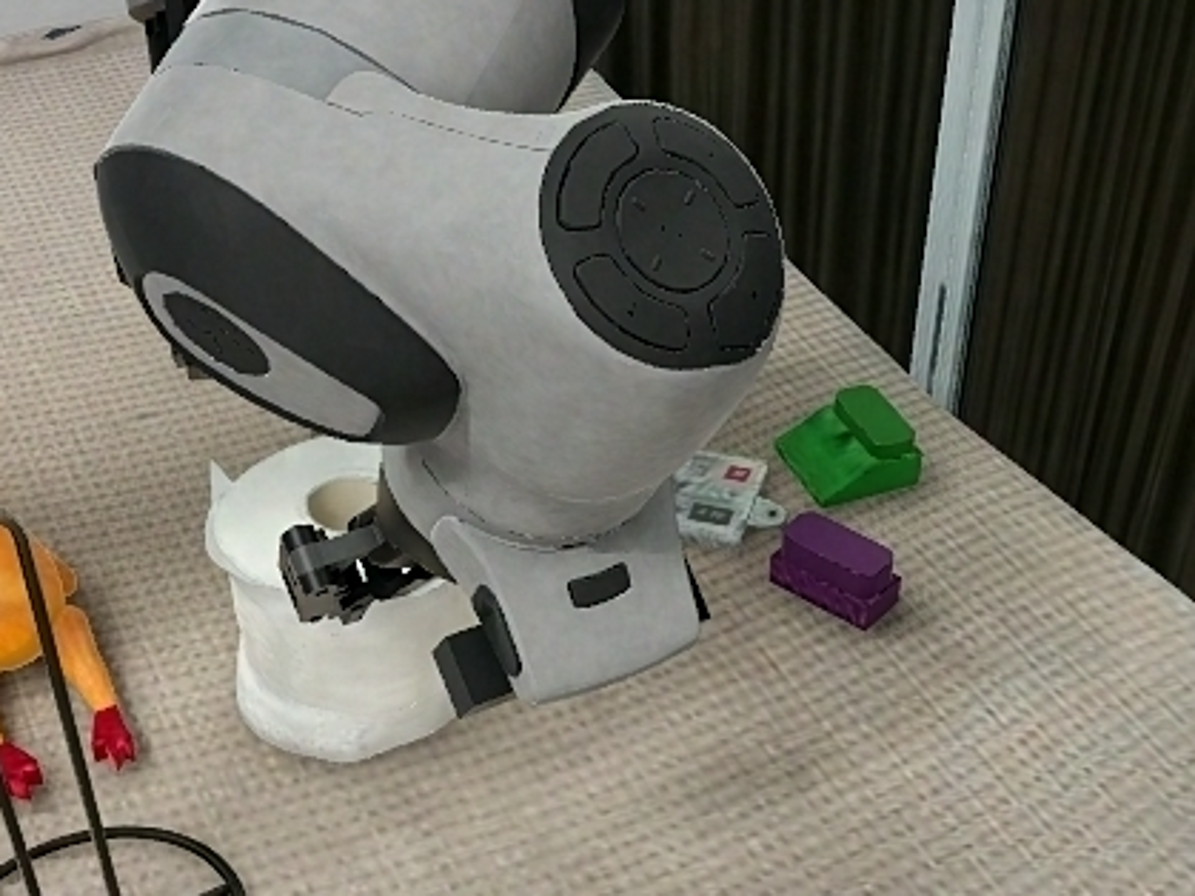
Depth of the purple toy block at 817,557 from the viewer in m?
0.898m
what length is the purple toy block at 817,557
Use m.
0.070m
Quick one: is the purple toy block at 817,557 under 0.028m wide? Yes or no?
No
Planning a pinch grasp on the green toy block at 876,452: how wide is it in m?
0.072m
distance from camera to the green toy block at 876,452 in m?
0.977m
